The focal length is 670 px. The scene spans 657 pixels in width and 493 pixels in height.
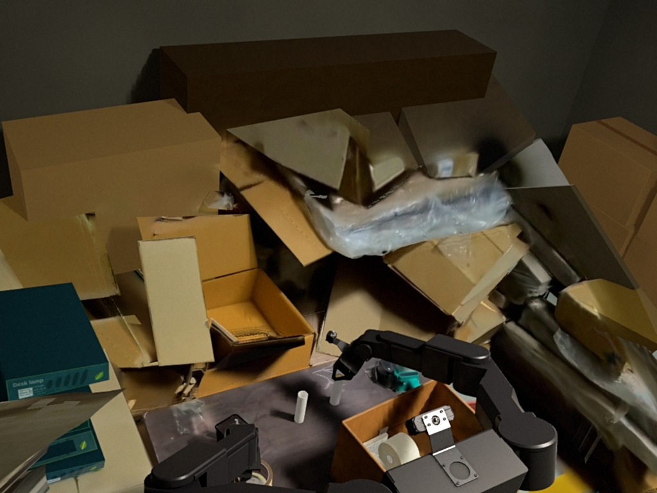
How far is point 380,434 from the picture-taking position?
1.903m

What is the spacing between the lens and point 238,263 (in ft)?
8.943

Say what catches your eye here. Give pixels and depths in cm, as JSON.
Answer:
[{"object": "yellowish carton", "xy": [591, 305], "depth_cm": 262.2}]

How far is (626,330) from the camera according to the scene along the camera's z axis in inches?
97.93

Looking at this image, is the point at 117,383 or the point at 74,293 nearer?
the point at 74,293

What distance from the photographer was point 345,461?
1.781m

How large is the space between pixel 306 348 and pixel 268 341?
1.163ft

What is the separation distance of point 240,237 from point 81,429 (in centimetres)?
120.2

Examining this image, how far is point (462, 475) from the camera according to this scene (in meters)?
1.250

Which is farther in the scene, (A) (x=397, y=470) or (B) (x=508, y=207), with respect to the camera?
(B) (x=508, y=207)

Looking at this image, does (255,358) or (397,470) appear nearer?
(397,470)

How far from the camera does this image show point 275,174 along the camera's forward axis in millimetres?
2985

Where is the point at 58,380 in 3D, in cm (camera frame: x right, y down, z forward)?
(-62.9, 31.2, 156.7)

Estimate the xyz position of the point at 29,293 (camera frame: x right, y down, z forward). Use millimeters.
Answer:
(-787, 124, 1770)

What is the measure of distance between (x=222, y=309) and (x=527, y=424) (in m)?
1.729

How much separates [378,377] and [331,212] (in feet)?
2.359

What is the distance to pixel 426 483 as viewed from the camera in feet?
4.022

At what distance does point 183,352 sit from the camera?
6.893 feet
